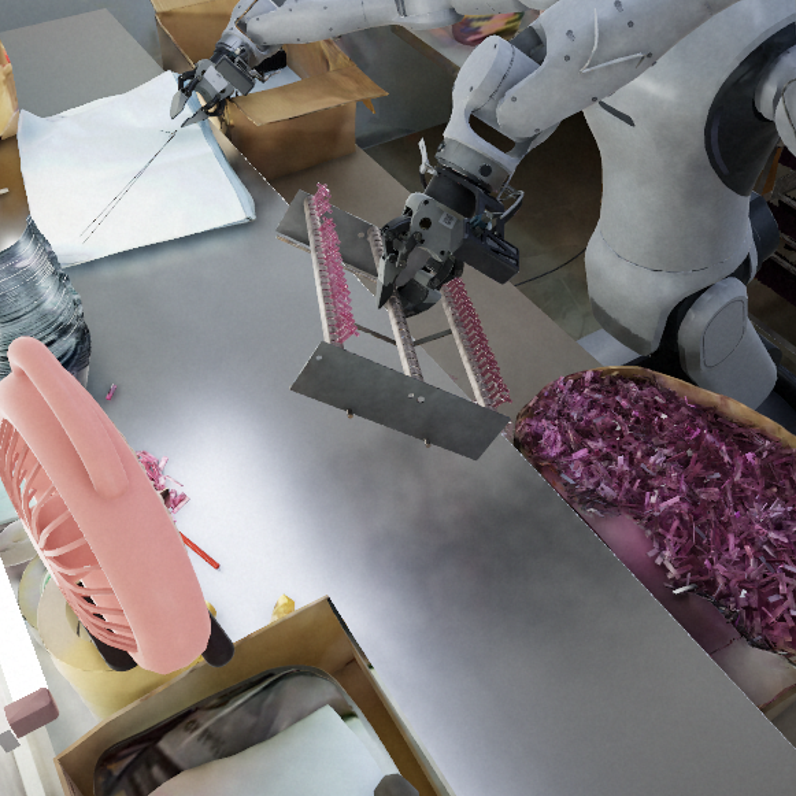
Report the depth value at the pink desk fan at <119, 540>. Report lengths in mm. Number only.
Answer:
538
The length of the pink desk fan at <119, 540> is what? Report lengths in mm. Number only.
Answer:
237
